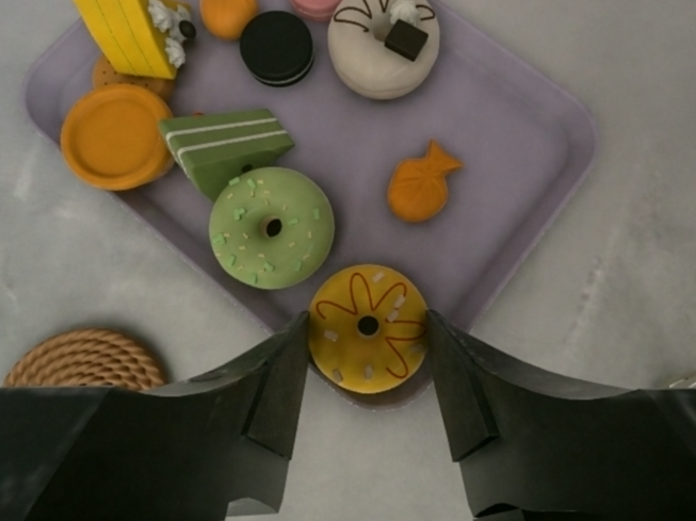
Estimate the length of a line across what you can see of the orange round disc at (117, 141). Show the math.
Physical size ~ 6.2 cm
Opposite edges: (114, 84), (120, 189)
Size in the image = sqrt((120 - 114)**2 + (189 - 84)**2) = 105 px
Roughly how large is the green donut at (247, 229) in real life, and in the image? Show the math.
Physical size ~ 6.6 cm
Opposite edges: (216, 200), (327, 255)
Size in the image = sqrt((327 - 216)**2 + (255 - 200)**2) = 124 px
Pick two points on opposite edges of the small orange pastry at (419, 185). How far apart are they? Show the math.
Physical size ~ 5.0 cm
Opposite edges: (397, 215), (446, 152)
Size in the image = sqrt((446 - 397)**2 + (215 - 152)**2) = 80 px
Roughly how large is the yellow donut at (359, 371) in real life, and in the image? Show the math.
Physical size ~ 6.5 cm
Opposite edges: (368, 264), (368, 393)
Size in the image = 393 - 264 = 129 px
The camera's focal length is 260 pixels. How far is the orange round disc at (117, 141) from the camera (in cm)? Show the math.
Depth = focal length * physical size / size in the image = 260 * 6.2 / 105 = 15.4 cm
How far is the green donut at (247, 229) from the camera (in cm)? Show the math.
Depth = focal length * physical size / size in the image = 260 * 6.6 / 124 = 13.8 cm
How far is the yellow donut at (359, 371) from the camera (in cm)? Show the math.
Depth = focal length * physical size / size in the image = 260 * 6.5 / 129 = 13.1 cm
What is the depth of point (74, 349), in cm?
15.1
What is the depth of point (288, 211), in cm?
13.7
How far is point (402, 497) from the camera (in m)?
0.148
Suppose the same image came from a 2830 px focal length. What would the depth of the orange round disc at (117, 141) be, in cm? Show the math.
Depth = focal length * physical size / size in the image = 2830 * 6.2 / 105 = 167.1 cm
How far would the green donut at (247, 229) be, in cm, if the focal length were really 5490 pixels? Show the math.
Depth = focal length * physical size / size in the image = 5490 * 6.6 / 124 = 292.2 cm
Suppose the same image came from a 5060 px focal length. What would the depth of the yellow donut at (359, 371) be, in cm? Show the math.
Depth = focal length * physical size / size in the image = 5060 * 6.5 / 129 = 255.0 cm
